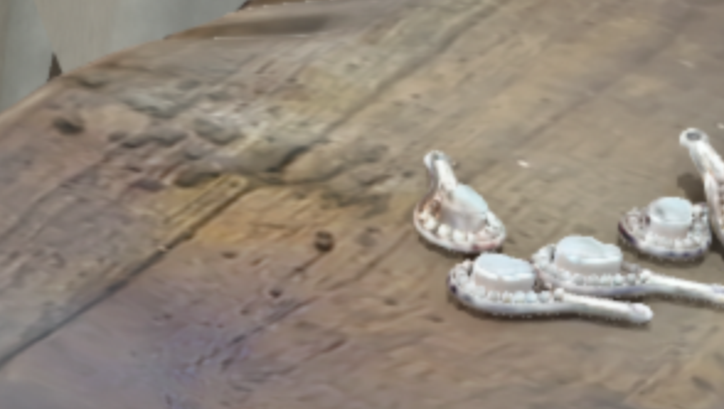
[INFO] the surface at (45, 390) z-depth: 56 centimetres.
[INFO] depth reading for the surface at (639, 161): 64 centimetres.
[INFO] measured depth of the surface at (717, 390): 59 centimetres.
